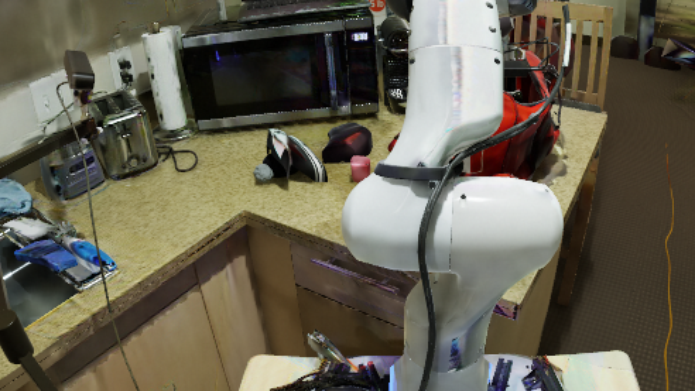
Tell me if the black microwave at 290,57 is wider than 40 cm.
1. No 2. Yes
=> 1
Measure longest side of the black microwave at 290,57.
1. 51 cm 2. 30 cm 3. 17 cm 4. 87 cm
=> 1
